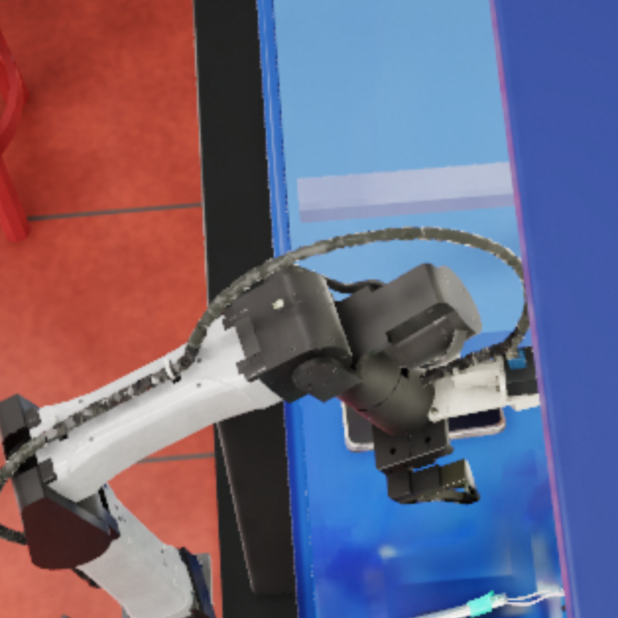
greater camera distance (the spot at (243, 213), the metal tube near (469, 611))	The spot at (243, 213).
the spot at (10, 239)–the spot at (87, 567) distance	5ft.
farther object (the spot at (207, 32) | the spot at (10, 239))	The spot at (10, 239).
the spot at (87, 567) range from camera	6ft.
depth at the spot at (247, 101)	9ft.
